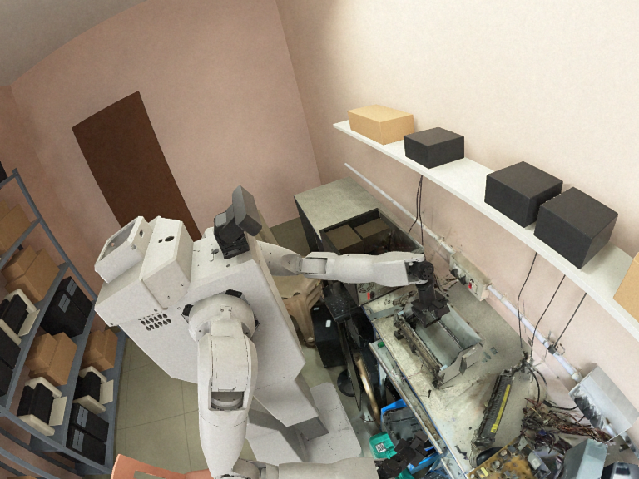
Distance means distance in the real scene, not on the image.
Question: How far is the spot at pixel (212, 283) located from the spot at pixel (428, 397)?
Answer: 80.0 cm

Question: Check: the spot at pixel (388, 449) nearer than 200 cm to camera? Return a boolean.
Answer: true

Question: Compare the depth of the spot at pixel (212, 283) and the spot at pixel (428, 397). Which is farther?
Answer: the spot at pixel (428, 397)

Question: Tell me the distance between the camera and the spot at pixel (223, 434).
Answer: 51.7 cm

